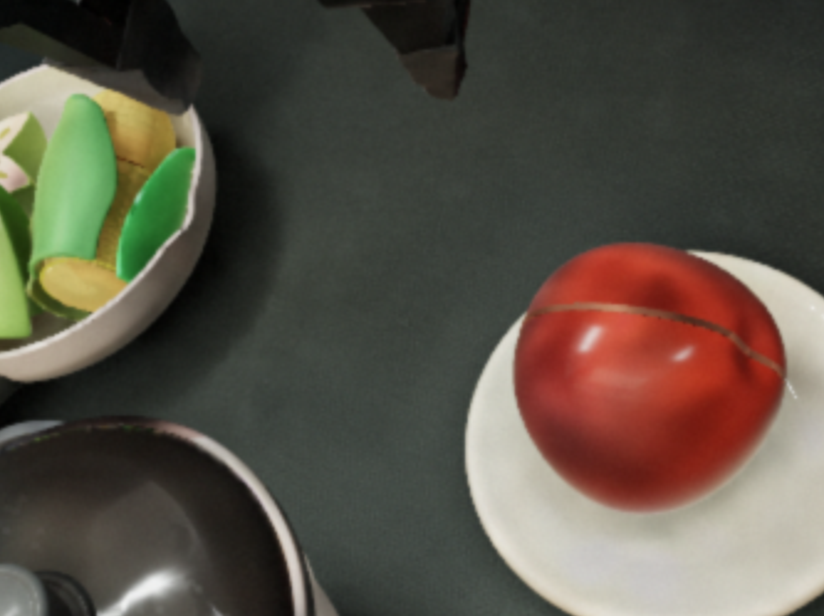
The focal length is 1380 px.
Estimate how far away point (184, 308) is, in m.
0.424
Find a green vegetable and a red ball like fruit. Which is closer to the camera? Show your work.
Green vegetable: pixel (90, 157), depth ≈ 40.9 cm
Red ball like fruit: pixel (590, 414), depth ≈ 29.4 cm
Depths: 29.4 < 40.9
Closer to the camera: red ball like fruit
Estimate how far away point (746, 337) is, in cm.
29.3
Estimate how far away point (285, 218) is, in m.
0.431
